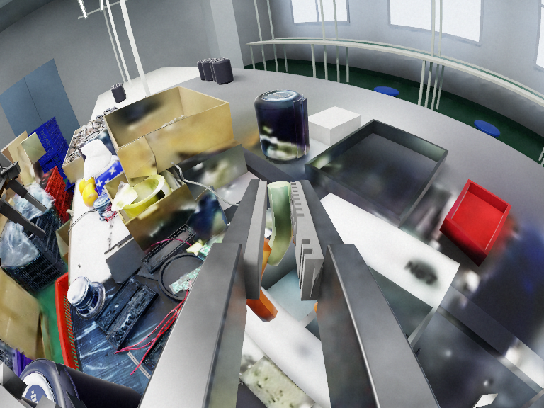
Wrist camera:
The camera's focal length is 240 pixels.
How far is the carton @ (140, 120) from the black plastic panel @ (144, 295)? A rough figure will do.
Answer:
Just about 53 cm.
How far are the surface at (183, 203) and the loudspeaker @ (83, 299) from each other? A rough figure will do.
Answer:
Around 26 cm, point to point.
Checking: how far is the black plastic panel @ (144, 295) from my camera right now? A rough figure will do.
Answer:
It's about 32 cm away.
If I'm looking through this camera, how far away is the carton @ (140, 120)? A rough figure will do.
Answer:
Close to 61 cm.
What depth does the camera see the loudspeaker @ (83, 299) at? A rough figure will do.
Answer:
Roughly 29 cm.
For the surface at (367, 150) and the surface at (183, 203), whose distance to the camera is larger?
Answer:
I think the surface at (367, 150).
